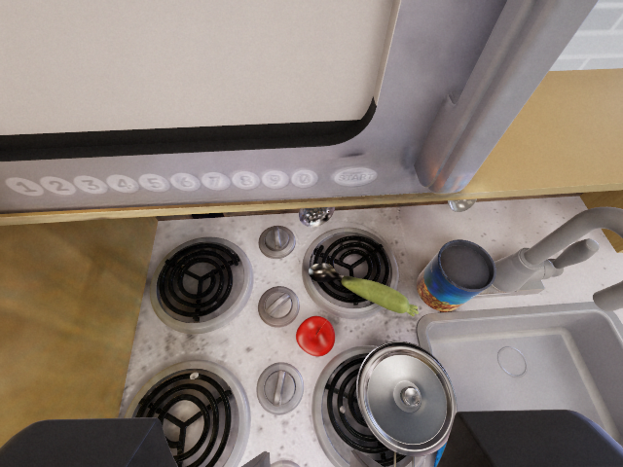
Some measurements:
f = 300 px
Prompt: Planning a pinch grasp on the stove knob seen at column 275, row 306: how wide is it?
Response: About 34 mm

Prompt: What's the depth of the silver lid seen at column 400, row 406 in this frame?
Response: About 297 mm

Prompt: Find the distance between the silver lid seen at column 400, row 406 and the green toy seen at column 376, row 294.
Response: About 121 mm

